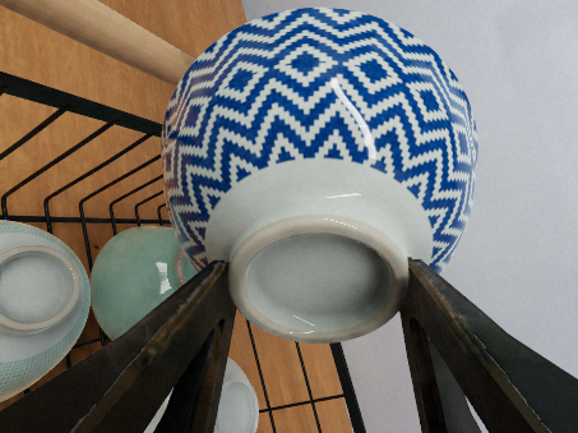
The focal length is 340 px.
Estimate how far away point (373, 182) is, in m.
0.083
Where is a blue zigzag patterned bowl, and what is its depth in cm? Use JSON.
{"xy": [329, 190], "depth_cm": 8.2}
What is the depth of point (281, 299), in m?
0.100
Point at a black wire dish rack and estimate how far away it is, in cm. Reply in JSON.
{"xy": [148, 50], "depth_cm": 16.4}
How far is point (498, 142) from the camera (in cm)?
57.1
